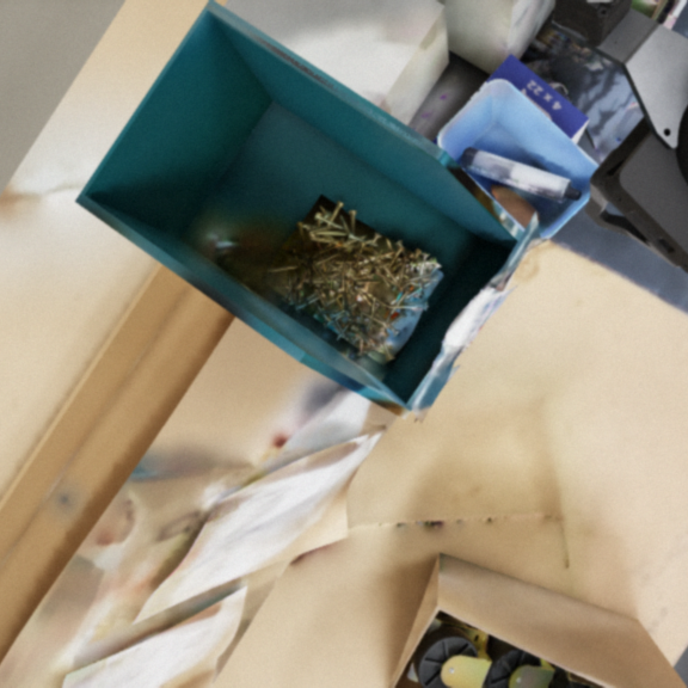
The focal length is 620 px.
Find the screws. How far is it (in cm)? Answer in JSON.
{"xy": [331, 247], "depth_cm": 41.5}
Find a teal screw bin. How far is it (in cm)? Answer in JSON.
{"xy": [231, 123], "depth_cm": 41.1}
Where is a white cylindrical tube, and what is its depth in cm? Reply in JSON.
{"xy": [502, 171], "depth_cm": 45.8}
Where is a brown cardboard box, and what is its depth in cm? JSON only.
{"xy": [581, 652], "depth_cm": 41.8}
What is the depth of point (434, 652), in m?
0.470
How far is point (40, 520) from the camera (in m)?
0.564
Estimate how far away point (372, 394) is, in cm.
34.8
